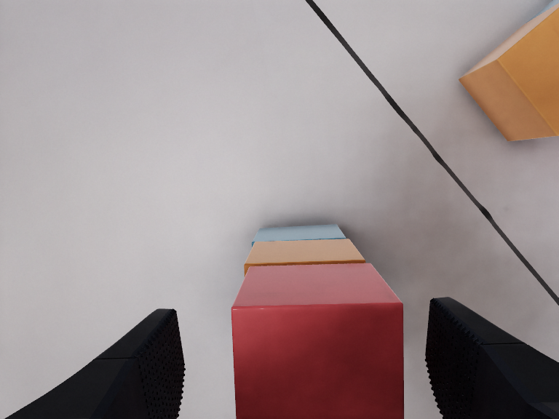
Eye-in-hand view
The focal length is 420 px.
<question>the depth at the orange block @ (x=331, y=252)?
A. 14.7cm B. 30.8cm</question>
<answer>A.</answer>
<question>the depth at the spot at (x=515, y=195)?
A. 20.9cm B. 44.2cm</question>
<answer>A.</answer>
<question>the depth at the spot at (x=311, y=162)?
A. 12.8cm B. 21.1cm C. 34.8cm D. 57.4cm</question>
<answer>B.</answer>
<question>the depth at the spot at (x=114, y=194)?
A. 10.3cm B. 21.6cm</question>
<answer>B.</answer>
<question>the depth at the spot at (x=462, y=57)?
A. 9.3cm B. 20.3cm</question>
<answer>B.</answer>
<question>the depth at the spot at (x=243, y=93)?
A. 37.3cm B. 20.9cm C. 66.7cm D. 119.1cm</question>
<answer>B.</answer>
